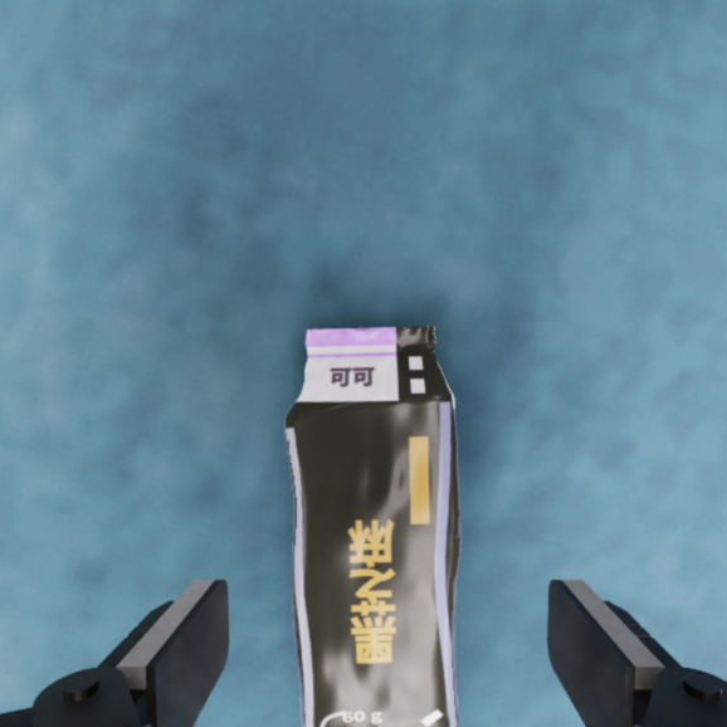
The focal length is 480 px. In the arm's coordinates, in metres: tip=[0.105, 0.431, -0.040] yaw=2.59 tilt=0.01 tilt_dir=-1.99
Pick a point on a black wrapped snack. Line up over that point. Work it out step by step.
Black wrapped snack: pixel (404, 538)
Spot straight below the gripper: (387, 572)
Error right in the picture ≈ 0.005 m
Error up in the picture ≈ 0.010 m
Picture right, in the arm's axes = (cos(yaw), sin(yaw)) = (cos(2.59), sin(2.59)) = (-0.852, 0.524)
Picture up, in the arm's axes = (-sin(yaw), cos(yaw)) = (-0.524, -0.852)
Move = error right × picture right + error up × picture up = 0.005 × (-0.852, 0.524) + 0.010 × (-0.524, -0.852) = (-0.010, -0.006) m
Goal = tip + move = (0.105, 0.431) + (-0.010, -0.006) = (0.095, 0.425) m
Length of the move = √((-0.010)² + (-0.006)²) = 0.012 m
Lined up before moving (within 0.02 m)? 0.012 < 0.02, so yes
